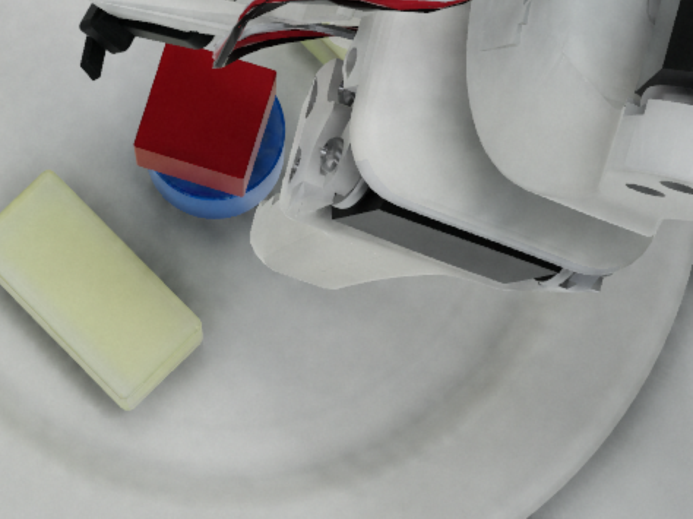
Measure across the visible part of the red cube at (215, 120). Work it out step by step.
Actual span ≈ 2.2 cm
Edges: (147, 99), (262, 135)
Span in the image = √((262 - 147)² + (135 - 99)²) = 121 px
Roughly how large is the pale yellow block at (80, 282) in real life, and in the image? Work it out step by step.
Actual span ≈ 4.2 cm
Edges: (6, 206), (169, 372)
Span in the image = √((169 - 6)² + (372 - 206)²) = 233 px
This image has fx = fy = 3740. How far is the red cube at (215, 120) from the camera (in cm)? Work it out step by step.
Depth = focal length × actual span / span in the image = 3740 × 2.2 / 121 = 68.0 cm
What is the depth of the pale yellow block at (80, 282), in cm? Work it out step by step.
Depth = focal length × actual span / span in the image = 3740 × 4.2 / 233 = 67.4 cm
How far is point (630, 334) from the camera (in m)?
0.671
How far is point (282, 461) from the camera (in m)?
0.680
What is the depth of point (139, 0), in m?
0.546
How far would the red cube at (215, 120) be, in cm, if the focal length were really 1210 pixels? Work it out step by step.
Depth = focal length × actual span / span in the image = 1210 × 2.2 / 121 = 22.0 cm
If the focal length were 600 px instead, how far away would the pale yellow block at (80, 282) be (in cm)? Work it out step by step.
Depth = focal length × actual span / span in the image = 600 × 4.2 / 233 = 10.8 cm
